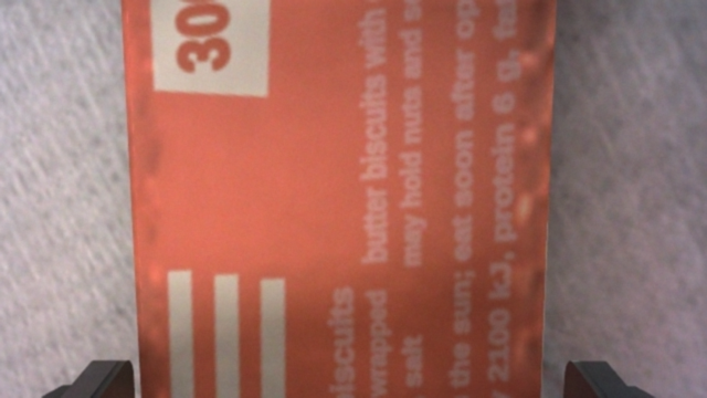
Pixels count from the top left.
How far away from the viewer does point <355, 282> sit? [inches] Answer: 5.8 inches.
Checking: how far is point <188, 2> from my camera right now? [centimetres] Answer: 14.5 centimetres.
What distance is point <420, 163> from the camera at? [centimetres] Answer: 14.1 centimetres.
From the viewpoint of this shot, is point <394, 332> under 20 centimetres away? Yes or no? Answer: Yes.
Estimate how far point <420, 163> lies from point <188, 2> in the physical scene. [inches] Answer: 2.1 inches.
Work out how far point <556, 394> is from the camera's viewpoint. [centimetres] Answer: 19.2 centimetres.
